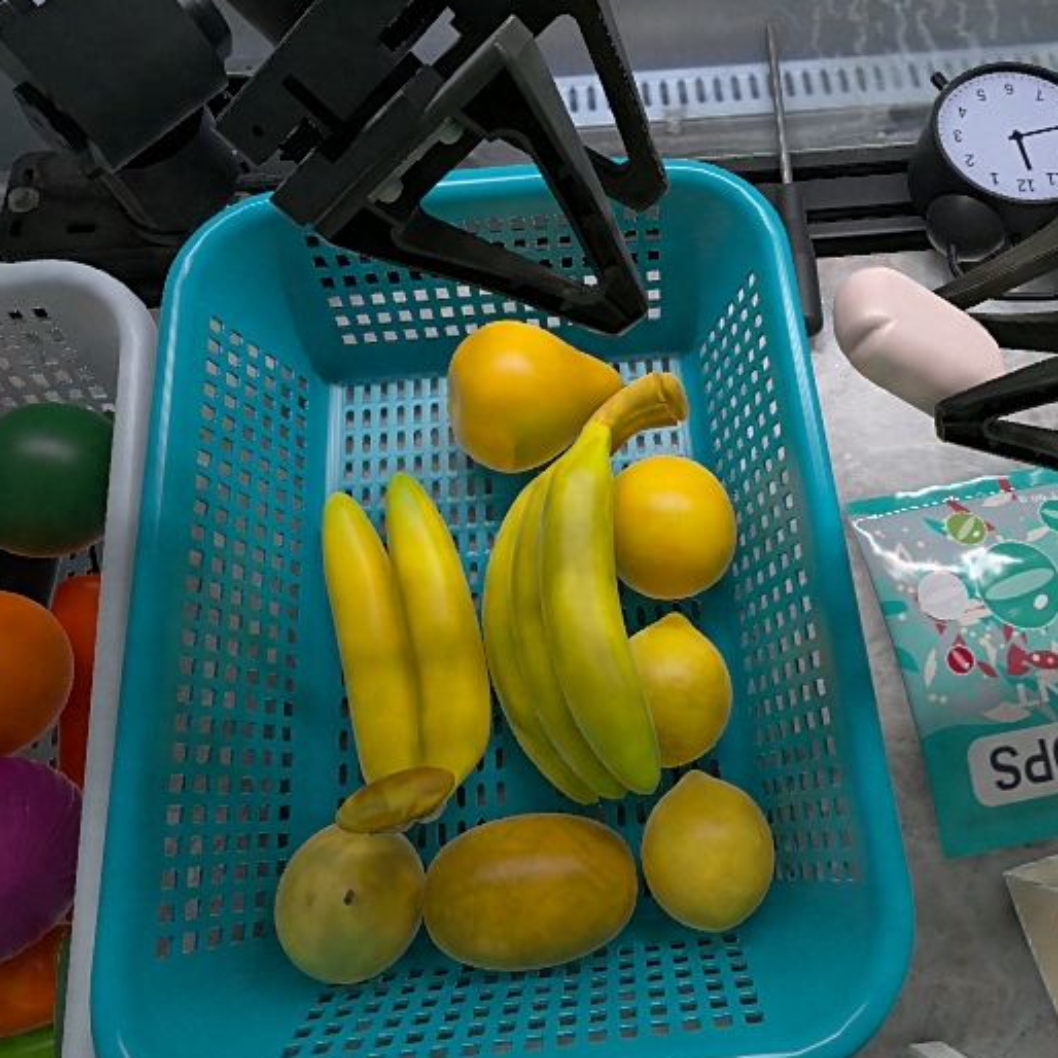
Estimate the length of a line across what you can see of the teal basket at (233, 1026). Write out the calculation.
Real size ≈ 26.7 cm
Opposite edges: (119, 687), (862, 625)
Apparent size = sqrt((862 - 119)^2 + (687 - 625)^2) = 746 px
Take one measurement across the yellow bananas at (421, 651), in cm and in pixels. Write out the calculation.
Real size ≈ 6.2 cm
Opposite edges: (339, 656), (483, 649)
Apparent size = sqrt((483 - 339)^2 + (656 - 649)^2) = 144 px
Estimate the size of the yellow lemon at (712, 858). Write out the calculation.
Real size ≈ 5.4 cm
Opposite edges: (656, 803), (759, 905)
Apparent size = sqrt((759 - 656)^2 + (905 - 803)^2) = 145 px
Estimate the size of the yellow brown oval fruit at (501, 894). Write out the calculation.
Real size ≈ 8.1 cm
Opposite edges: (424, 902), (635, 881)
Apparent size = sqrt((635 - 424)^2 + (902 - 881)^2) = 212 px
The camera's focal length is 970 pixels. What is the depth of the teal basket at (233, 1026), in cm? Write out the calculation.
Depth = focal length * real size / apparent size = 970 * 26.7 / 746 = 34.7 cm
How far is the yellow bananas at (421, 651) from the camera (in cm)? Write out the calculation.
Depth = focal length * real size / apparent size = 970 * 6.2 / 144 = 41.8 cm
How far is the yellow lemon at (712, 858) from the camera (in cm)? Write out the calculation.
Depth = focal length * real size / apparent size = 970 * 5.4 / 145 = 36.1 cm
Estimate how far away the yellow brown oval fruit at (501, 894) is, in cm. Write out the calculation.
Depth = focal length * real size / apparent size = 970 * 8.1 / 212 = 37.1 cm
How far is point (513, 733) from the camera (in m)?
0.436
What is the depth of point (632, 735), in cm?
36.5
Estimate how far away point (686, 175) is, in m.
0.436
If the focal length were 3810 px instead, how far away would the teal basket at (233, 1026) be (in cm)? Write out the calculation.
Depth = focal length * real size / apparent size = 3810 * 26.7 / 746 = 136.4 cm
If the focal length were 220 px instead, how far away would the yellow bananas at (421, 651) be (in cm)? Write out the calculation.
Depth = focal length * real size / apparent size = 220 * 6.2 / 144 = 9.5 cm
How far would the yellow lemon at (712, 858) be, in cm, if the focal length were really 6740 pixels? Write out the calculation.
Depth = focal length * real size / apparent size = 6740 * 5.4 / 145 = 251.0 cm
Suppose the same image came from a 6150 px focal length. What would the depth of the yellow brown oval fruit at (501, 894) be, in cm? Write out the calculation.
Depth = focal length * real size / apparent size = 6150 * 8.1 / 212 = 235.0 cm
